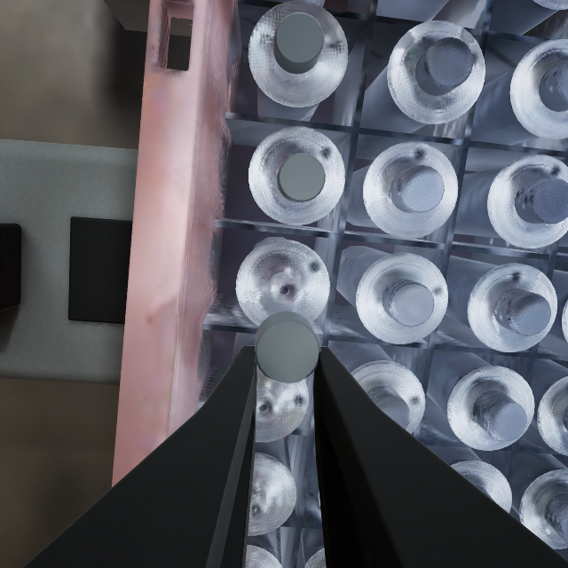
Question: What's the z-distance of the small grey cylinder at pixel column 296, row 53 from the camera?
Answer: 15.0 cm

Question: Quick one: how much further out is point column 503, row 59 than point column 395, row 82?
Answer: 3.7 cm

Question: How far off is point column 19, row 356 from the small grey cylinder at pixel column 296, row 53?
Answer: 99.3 cm

